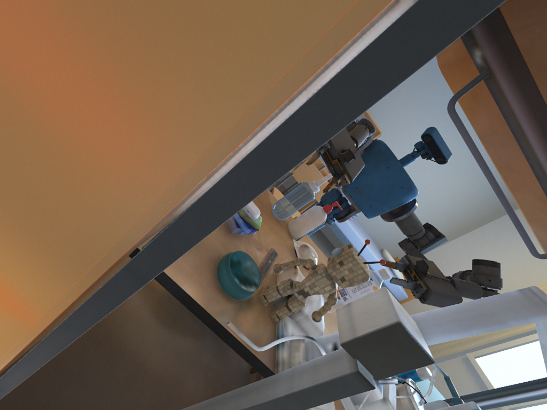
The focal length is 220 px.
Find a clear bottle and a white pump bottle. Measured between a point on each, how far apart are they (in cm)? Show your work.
Clear bottle: pixel (280, 206), depth ≈ 72.9 cm
White pump bottle: pixel (308, 219), depth ≈ 73.9 cm
Difference in the image plane ≈ 10.5 cm
Depth difference = 73.9 - 72.9 = 1.0 cm
Straight-line distance = √(difference in the image plane² + depth difference²) = √(10.5² + 1.0²) = 10.5 cm
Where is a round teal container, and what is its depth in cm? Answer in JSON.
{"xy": [220, 274], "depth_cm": 37.8}
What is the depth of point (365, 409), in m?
0.440
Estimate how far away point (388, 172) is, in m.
0.893
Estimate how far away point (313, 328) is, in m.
0.462
